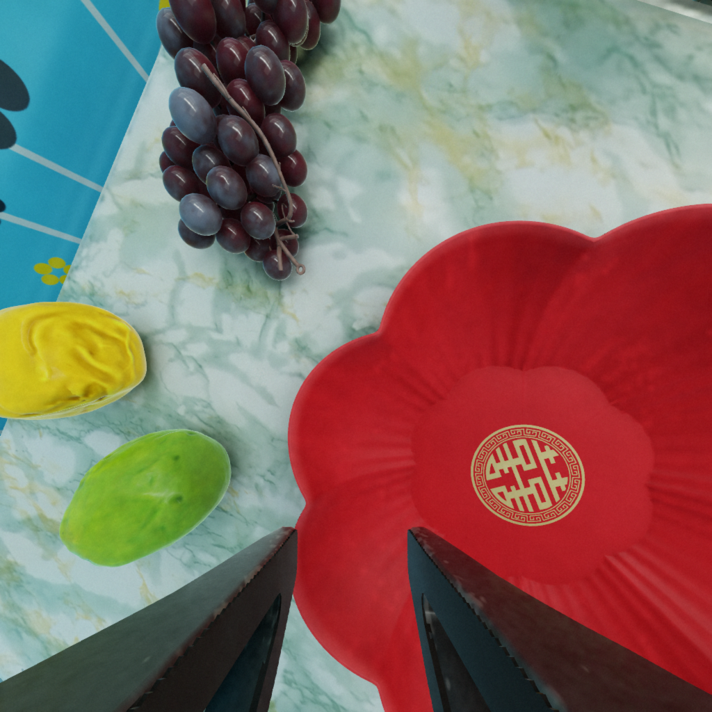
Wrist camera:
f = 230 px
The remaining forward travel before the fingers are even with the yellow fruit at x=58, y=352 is 6.1 cm.
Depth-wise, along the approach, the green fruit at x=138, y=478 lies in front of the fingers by 5.3 cm.
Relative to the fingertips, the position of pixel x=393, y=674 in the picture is lower.
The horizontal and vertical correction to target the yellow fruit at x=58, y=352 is 16.4 cm left and 5.8 cm up.
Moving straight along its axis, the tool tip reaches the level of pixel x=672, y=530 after 5.8 cm.
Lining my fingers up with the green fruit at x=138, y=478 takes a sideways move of 10.8 cm left.
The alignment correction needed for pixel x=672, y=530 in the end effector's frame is 16.6 cm right and 3.5 cm down.
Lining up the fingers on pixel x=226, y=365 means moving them 9.6 cm left and 5.1 cm up.
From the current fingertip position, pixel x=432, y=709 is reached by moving 3.8 cm right, 11.8 cm down and 5.5 cm forward.
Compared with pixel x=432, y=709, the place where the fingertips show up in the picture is higher.
